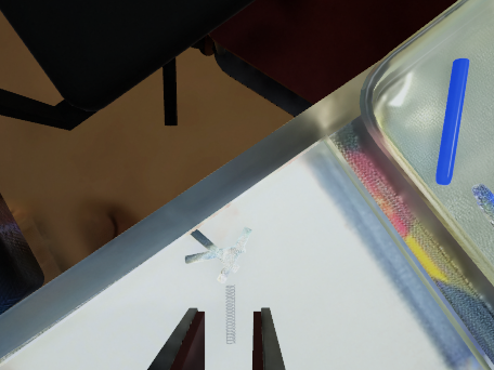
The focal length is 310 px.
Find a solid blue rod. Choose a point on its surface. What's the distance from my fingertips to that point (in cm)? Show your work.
Where the fingertips would meet: pixel (229, 340), depth ≈ 12.2 cm
Solid blue rod: pixel (446, 156), depth ≈ 13.7 cm
Forward = object depth - fingertip depth = 13.7 - 12.2 = 1.5 cm
Right of the fingertips ≈ 9.4 cm
Down from the fingertips ≈ -7.3 cm
Distance = √(forward² + right² + down²) = √(1.5² + 9.4² + (-7.3)²) = 12.0 cm
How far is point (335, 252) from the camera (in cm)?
14.5
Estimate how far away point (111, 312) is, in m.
0.145
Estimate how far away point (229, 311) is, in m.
0.145
